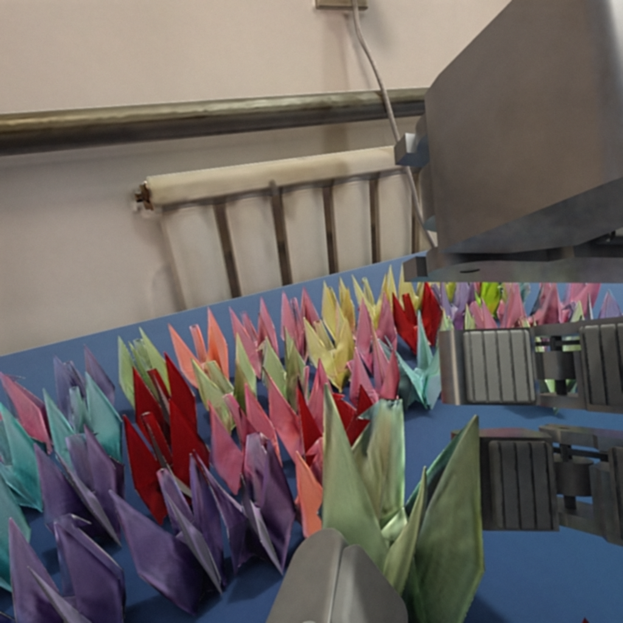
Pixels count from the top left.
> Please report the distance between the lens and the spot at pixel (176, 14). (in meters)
I'd estimate 0.492 m.
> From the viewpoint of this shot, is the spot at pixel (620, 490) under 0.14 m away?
Yes.
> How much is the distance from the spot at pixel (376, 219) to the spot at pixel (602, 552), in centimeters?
That's roughly 54.1 cm.
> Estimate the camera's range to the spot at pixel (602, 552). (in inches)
7.1 in from the camera.
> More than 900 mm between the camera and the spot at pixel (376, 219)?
No.
